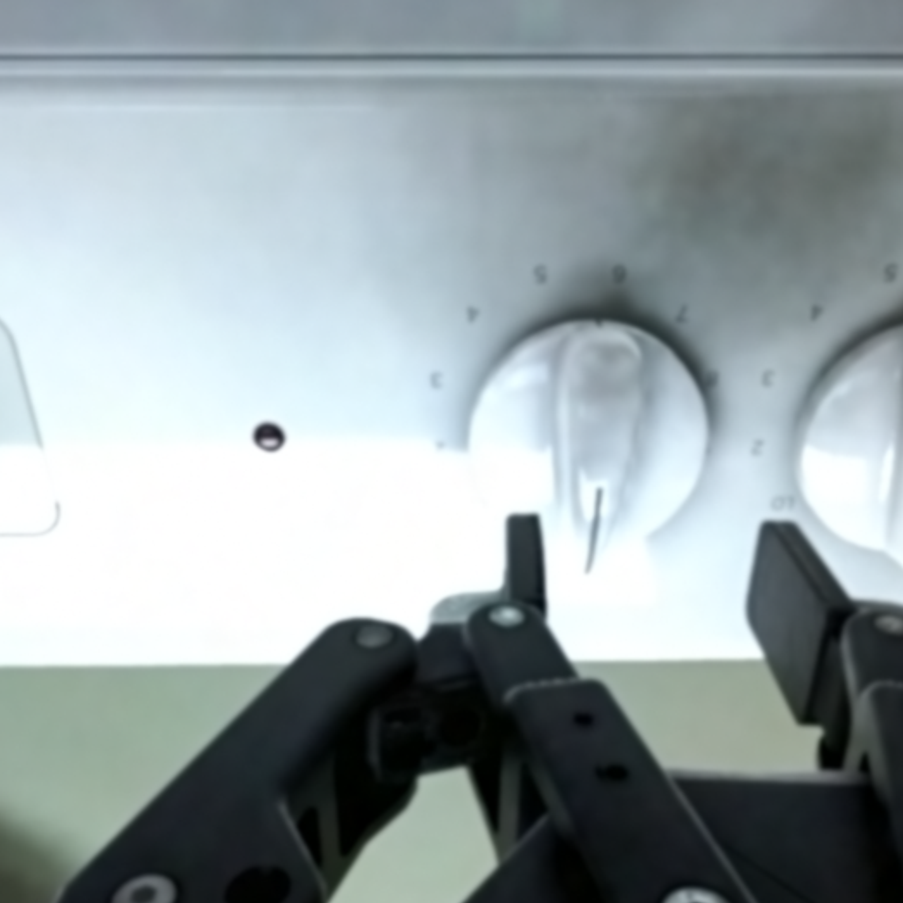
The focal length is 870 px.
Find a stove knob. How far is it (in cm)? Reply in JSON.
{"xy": [625, 437], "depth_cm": 16.7}
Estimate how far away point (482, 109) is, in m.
0.163
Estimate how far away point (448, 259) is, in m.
0.176
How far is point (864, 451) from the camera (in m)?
0.187
